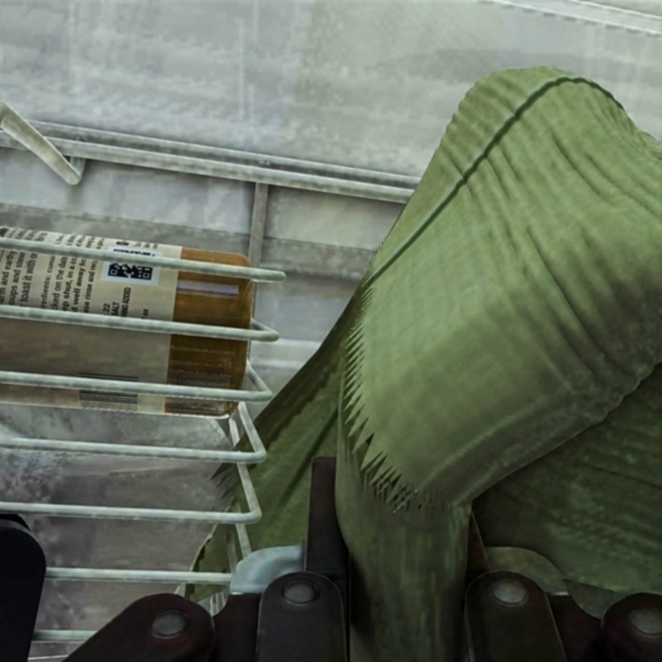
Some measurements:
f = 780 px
nearer the camera? the surface at [230, 221] or the surface at [432, 346] surface at [432, 346]
Find which of the surface at [32, 122] and the surface at [85, 347] lies farther from the camera. surface at [32, 122]
how far is the surface at [618, 108] from the surface at [423, 201] in real life
I need it in m. Just the number. 0.05
Does the surface at [618, 108] sit beyond the 0.07 m mark from the camera? Answer yes or no. Yes.
